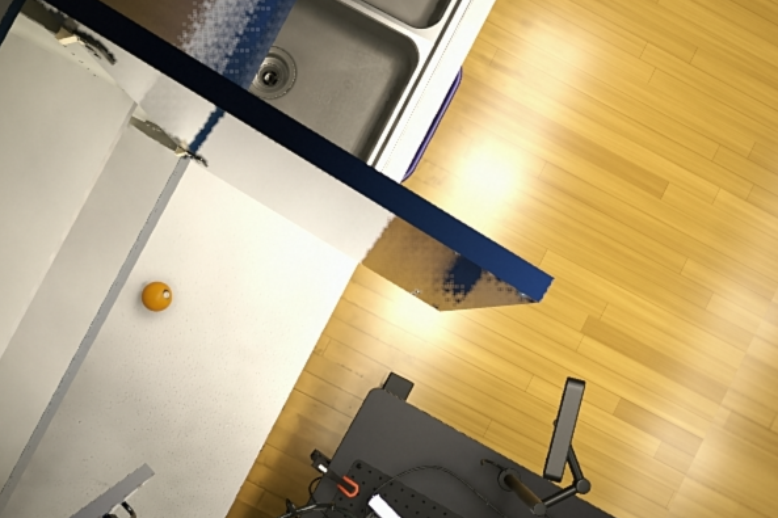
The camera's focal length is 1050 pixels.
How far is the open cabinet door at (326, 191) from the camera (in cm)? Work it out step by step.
Real size ≈ 41.9 cm
Edges: (77, 39), (513, 305)
Size in pixels = √((513 − 77)² + (305 − 39)²) = 511 px
Distance from the camera = focal length × real size / size in pixels = 1050 × 41.9 / 511 = 86.1 cm
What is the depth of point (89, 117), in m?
1.177
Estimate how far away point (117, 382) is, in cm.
212.4
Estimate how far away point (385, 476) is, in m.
2.163
